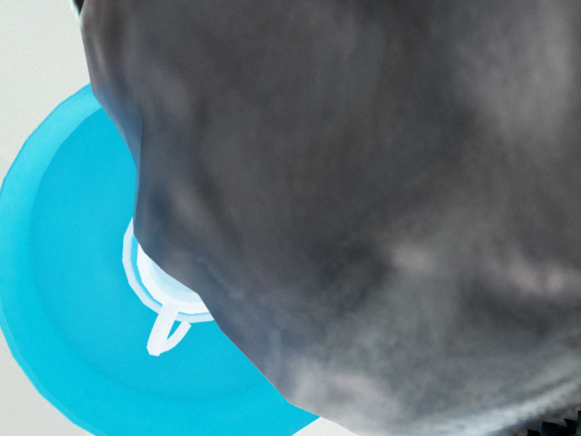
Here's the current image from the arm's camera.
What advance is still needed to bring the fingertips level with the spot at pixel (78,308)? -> ~3.4 centimetres
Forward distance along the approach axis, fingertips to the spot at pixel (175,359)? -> ~3.0 centimetres
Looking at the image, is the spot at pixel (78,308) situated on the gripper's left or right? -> left
